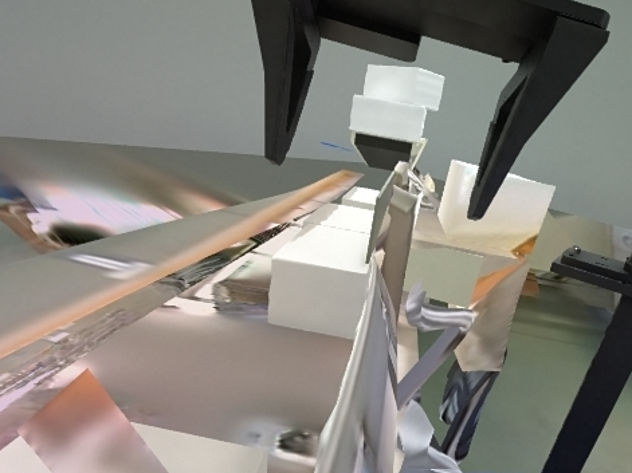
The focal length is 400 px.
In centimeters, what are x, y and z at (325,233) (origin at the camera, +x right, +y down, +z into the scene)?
(1.5, 0.2, 44.6)

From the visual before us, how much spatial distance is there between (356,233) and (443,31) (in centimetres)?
28.4

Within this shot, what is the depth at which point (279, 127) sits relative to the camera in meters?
0.186

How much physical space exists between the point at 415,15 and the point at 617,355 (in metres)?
0.465

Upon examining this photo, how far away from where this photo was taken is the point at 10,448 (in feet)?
0.464

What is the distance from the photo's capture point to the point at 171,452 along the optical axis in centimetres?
14.2

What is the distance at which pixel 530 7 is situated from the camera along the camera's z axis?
0.151 meters

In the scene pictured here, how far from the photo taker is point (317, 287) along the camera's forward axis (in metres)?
0.351

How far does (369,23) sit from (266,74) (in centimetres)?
6.4

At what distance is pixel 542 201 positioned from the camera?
0.373 metres

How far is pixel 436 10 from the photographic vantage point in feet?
0.569

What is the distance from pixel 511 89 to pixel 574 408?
1.556 ft

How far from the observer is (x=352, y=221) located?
51.6cm

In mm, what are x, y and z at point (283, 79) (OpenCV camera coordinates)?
(-10, -62, 179)

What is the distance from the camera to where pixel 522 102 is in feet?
0.516

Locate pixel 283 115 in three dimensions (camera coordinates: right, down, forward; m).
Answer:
(-0.011, -0.050, 0.187)
